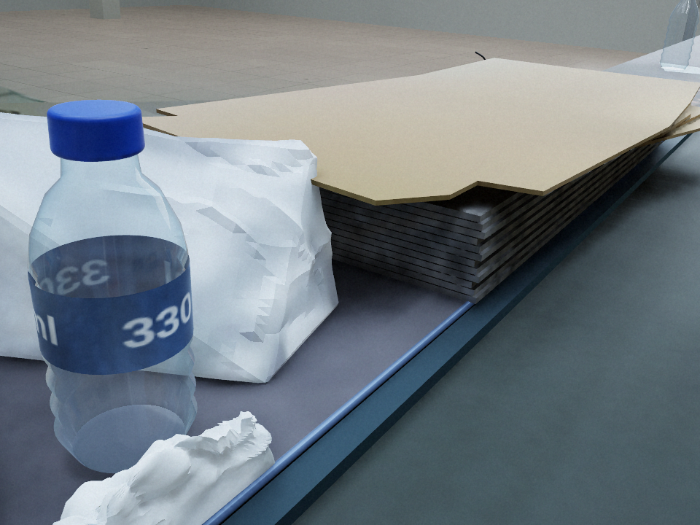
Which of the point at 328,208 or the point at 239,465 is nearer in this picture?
the point at 239,465

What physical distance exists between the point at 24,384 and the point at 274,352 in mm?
116

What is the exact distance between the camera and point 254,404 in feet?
1.024

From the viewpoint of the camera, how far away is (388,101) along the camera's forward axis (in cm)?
59.9

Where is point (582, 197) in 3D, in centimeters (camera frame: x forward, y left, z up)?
(56.3, -19.0, 5.3)

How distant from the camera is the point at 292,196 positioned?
36.9 centimetres

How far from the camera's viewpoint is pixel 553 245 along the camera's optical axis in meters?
0.513

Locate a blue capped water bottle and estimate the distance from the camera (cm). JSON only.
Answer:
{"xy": [124, 224], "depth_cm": 22.9}

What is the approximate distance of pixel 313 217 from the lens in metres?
0.384

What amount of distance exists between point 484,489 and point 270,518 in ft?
0.297

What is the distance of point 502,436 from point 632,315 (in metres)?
0.166

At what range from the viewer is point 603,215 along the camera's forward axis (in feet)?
1.926

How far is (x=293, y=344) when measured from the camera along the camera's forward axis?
351 millimetres

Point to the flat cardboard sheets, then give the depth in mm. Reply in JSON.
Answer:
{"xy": [552, 114], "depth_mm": 581}

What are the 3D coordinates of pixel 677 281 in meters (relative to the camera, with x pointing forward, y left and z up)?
(0.485, -0.231, -0.014)

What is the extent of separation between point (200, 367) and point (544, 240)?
0.932 feet

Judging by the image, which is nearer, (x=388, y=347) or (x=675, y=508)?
(x=675, y=508)

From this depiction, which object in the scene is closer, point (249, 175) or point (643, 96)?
point (249, 175)

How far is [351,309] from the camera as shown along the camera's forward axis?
0.400 meters
